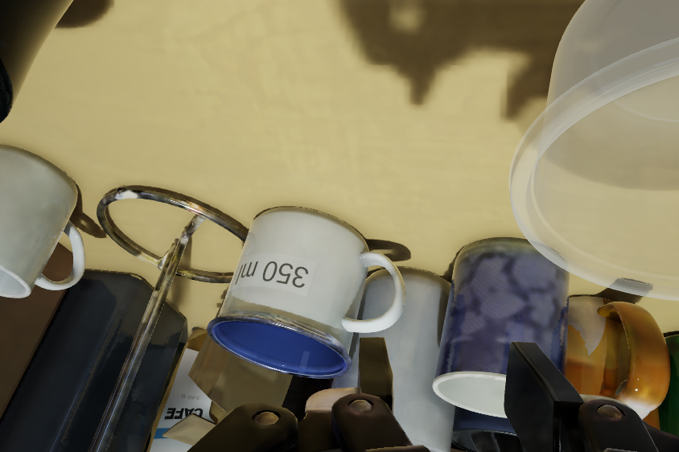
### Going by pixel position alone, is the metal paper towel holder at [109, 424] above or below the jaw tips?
below

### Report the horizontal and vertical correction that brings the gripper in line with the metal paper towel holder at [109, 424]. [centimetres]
left: 18.0 cm; down: 12.8 cm

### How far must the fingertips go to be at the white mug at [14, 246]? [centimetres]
33.9 cm

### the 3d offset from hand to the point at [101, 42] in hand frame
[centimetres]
left: 15.2 cm; up: 10.7 cm; forward: 16.8 cm

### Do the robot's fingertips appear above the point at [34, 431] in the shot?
yes

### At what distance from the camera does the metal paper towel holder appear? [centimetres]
38.8 cm

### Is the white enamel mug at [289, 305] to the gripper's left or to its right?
left

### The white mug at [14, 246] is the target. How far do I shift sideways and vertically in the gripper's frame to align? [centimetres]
left: 24.5 cm; down: 1.6 cm

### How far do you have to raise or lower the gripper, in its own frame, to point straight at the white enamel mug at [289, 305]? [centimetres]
down: 4.5 cm

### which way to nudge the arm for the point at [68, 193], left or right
left

